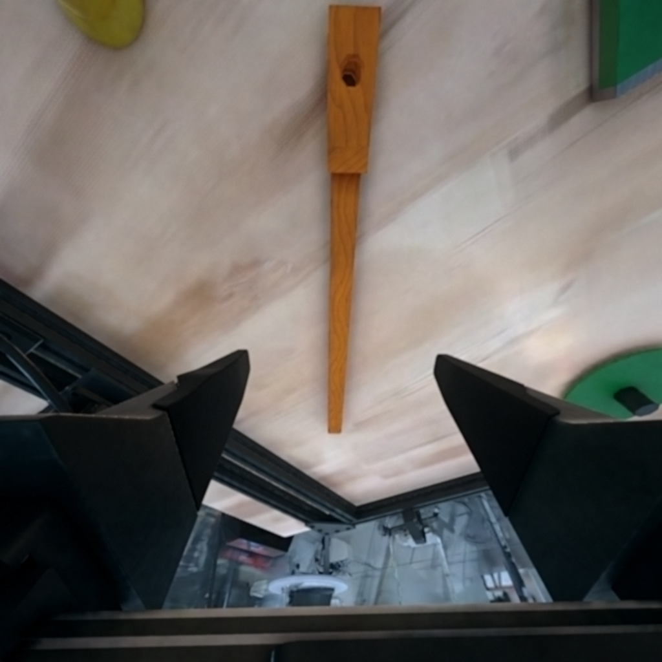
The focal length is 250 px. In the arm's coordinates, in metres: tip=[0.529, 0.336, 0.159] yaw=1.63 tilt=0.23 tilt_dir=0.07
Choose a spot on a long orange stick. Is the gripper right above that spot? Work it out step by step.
Long orange stick: at (344, 50)
Where the gripper would land: (339, 300)
Offset right in the image ≈ -0.003 m
Offset up in the image ≈ 0.107 m
Image right, in the arm's axes = (cos(yaw), sin(yaw)) = (cos(1.63), sin(1.63)) = (-0.059, 0.998)
Image up, in the arm's axes = (-sin(yaw), cos(yaw)) = (-0.998, -0.059)
Move = offset right · image right + offset up · image up = -0.003 · (-0.059, 0.998) + 0.107 · (-0.998, -0.059) = (-0.107, -0.009) m
Target = tip + move = (0.529, 0.336) + (-0.107, -0.009) = (0.422, 0.327) m
Length of the move = √((-0.107)² + (-0.009)²) = 0.107 m
Lined up (within 0.02 m)? 0.107 ≥ 0.02, so no
